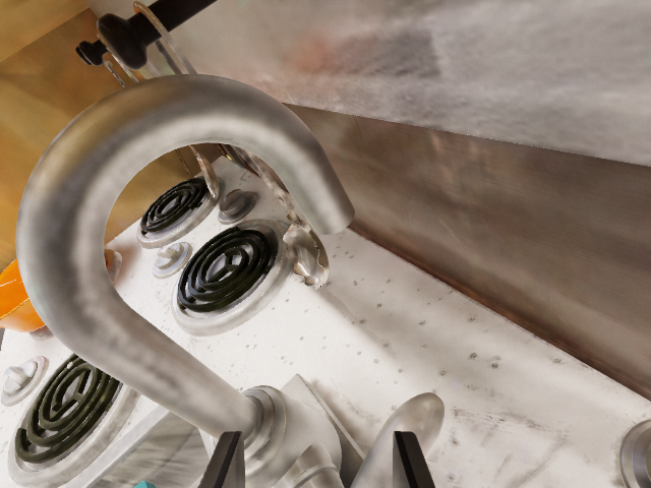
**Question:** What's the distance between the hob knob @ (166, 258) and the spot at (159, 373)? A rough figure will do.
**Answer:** ~33 cm

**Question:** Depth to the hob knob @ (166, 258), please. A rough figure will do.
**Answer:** ~41 cm

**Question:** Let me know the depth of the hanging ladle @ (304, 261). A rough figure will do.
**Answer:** ~21 cm

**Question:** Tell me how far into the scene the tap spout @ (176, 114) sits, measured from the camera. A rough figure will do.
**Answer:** ~9 cm

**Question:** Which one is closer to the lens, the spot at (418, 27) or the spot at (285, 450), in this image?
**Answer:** the spot at (418, 27)

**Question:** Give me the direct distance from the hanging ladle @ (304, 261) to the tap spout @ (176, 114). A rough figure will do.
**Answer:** ~13 cm

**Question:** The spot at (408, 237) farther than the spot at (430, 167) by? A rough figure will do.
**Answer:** ~8 cm

